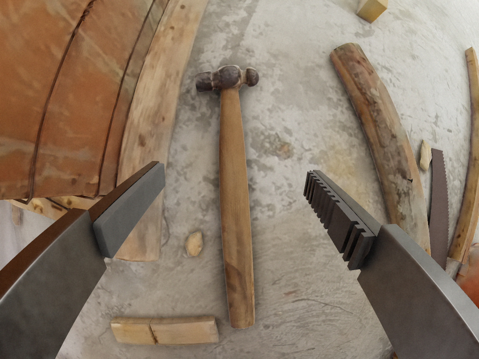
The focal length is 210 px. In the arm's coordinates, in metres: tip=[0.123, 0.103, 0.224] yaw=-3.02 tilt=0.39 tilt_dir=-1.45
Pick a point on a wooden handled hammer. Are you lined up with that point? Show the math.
Wooden handled hammer: at (235, 196)
Going straight down, the gripper lands at: (233, 181)
Error right in the picture ~ 0.003 m
Error up in the picture ~ -0.016 m
Picture right, in the arm's axes = (cos(yaw), sin(yaw)) = (cos(-3.02), sin(-3.02)) = (-0.993, -0.121)
Picture up, in the arm's axes = (-sin(yaw), cos(yaw)) = (0.121, -0.993)
Move = error right * picture right + error up * picture up = 0.003 * (-0.993, -0.121) + (-0.016) * (0.121, -0.993) = (-0.005, 0.016) m
New position = tip + move = (0.123, 0.103) + (-0.005, 0.016) = (0.118, 0.119) m
Distance to move = sqrt((-0.005)**2 + 0.016**2) = 0.017 m
Lined up (within 0.02 m)? 0.017 < 0.02, so yes
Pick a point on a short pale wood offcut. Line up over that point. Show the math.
Short pale wood offcut: at (186, 333)
Going straight down, the gripper lands at: (233, 181)
Error right in the picture ~ -0.053 m
Error up in the picture ~ -0.210 m
Picture right, in the arm's axes = (cos(yaw), sin(yaw)) = (cos(-3.02), sin(-3.02)) = (-0.993, -0.121)
Picture up, in the arm's axes = (-sin(yaw), cos(yaw)) = (0.121, -0.993)
Move = error right * picture right + error up * picture up = -0.053 * (-0.993, -0.121) + (-0.210) * (0.121, -0.993) = (0.027, 0.215) m
New position = tip + move = (0.123, 0.103) + (0.027, 0.215) = (0.150, 0.318) m
Distance to move = sqrt(0.027**2 + 0.215**2) = 0.217 m
Lined up already (within 0.02 m)? 0.217 >= 0.02, so no
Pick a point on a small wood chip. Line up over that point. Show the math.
Small wood chip: at (192, 241)
Going straight down, the gripper lands at: (233, 181)
Error right in the picture ~ -0.045 m
Error up in the picture ~ -0.074 m
Picture right, in the arm's axes = (cos(yaw), sin(yaw)) = (cos(-3.02), sin(-3.02)) = (-0.993, -0.121)
Picture up, in the arm's axes = (-sin(yaw), cos(yaw)) = (0.121, -0.993)
Move = error right * picture right + error up * picture up = -0.045 * (-0.993, -0.121) + (-0.074) * (0.121, -0.993) = (0.036, 0.079) m
New position = tip + move = (0.123, 0.103) + (0.036, 0.079) = (0.159, 0.182) m
Distance to move = sqrt(0.036**2 + 0.079**2) = 0.087 m
Lined up already (within 0.02 m)? 0.087 >= 0.02, so no
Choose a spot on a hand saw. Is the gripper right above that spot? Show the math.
Hand saw: at (440, 216)
Going straight down, the gripper lands at: (233, 181)
Error right in the picture ~ 0.376 m
Error up in the picture ~ -0.043 m
Picture right, in the arm's axes = (cos(yaw), sin(yaw)) = (cos(-3.02), sin(-3.02)) = (-0.993, -0.121)
Picture up, in the arm's axes = (-sin(yaw), cos(yaw)) = (0.121, -0.993)
Move = error right * picture right + error up * picture up = 0.376 * (-0.993, -0.121) + (-0.043) * (0.121, -0.993) = (-0.379, -0.003) m
New position = tip + move = (0.123, 0.103) + (-0.379, -0.003) = (-0.256, 0.100) m
Distance to move = sqrt((-0.379)**2 + (-0.003)**2) = 0.379 m
Lined up (within 0.02 m)? 0.379 >= 0.02, so no
